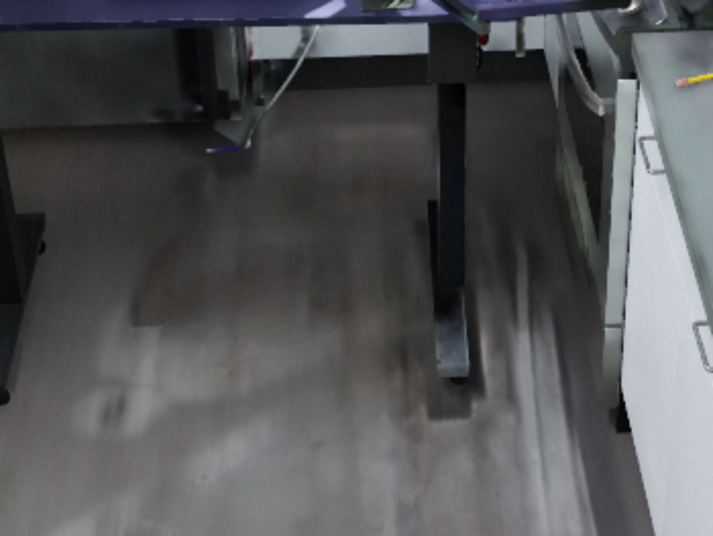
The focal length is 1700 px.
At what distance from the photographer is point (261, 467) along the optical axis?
333.5cm

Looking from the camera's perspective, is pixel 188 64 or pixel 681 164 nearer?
pixel 681 164

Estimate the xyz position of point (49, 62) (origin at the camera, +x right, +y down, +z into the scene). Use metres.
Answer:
(-0.742, -0.499, 4.135)

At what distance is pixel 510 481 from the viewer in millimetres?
3270

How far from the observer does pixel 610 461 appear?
10.832 feet

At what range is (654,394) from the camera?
113.57 inches

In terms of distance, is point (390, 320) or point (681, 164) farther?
point (390, 320)

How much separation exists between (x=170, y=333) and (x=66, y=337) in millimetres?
222

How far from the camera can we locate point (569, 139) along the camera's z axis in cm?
359.5

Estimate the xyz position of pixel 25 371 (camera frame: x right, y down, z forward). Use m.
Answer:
(-0.690, 0.216, 3.598)

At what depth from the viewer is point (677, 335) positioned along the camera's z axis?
2.641 m

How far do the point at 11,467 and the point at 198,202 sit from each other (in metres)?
0.935

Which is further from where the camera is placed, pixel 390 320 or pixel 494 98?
pixel 494 98

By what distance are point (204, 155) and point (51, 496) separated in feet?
3.909

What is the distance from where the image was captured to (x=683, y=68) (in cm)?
269.8

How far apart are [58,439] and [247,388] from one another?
1.285ft

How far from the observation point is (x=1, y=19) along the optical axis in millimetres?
2958
